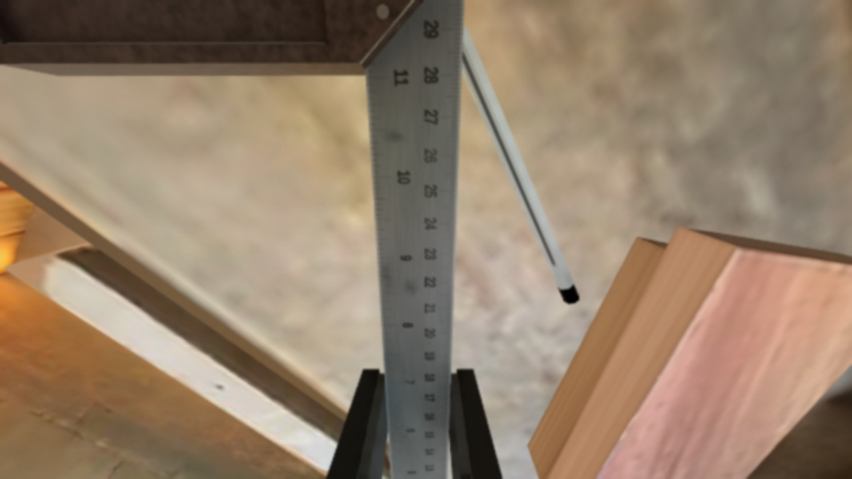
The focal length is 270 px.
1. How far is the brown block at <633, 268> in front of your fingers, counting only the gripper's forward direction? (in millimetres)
37 mm
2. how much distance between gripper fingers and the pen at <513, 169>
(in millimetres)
103 mm
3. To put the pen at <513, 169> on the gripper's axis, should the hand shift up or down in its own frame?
Up
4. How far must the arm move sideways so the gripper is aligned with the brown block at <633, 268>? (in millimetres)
Right by 105 mm
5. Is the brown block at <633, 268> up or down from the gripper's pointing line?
Up
